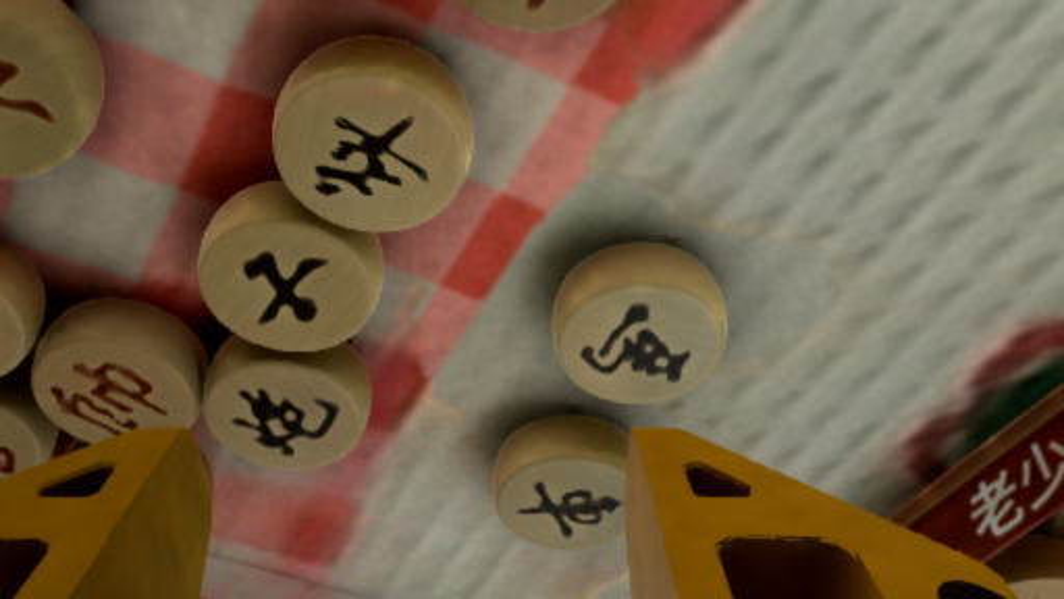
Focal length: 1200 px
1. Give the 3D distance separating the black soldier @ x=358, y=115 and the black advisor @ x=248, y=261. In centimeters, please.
My estimate is 3 cm.
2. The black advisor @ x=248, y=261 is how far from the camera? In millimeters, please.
168 mm from the camera.
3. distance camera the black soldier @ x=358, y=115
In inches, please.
Around 6 in.
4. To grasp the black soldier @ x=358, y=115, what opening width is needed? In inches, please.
About 1 in.
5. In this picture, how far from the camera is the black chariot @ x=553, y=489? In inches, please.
8 in.
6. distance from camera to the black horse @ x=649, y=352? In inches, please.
About 7 in.
